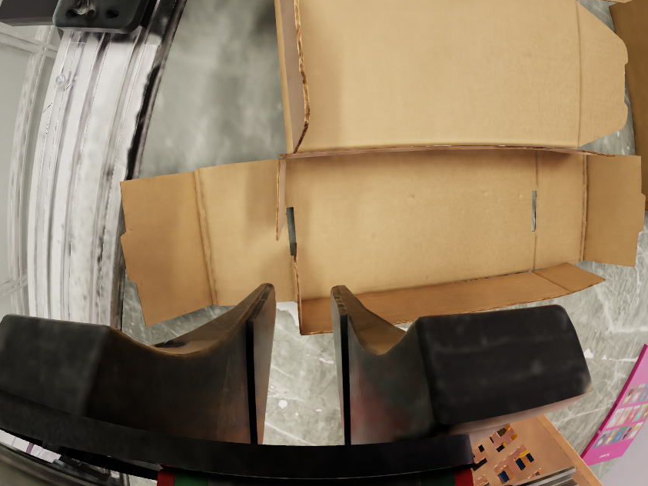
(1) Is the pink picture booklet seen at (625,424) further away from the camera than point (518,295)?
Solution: yes
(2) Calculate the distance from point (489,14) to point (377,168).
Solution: 11.2 centimetres
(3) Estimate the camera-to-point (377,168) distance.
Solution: 20.5 centimetres
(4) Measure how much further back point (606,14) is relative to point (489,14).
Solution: 5.5 centimetres
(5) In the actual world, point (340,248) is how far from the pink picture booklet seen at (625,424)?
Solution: 48.9 centimetres
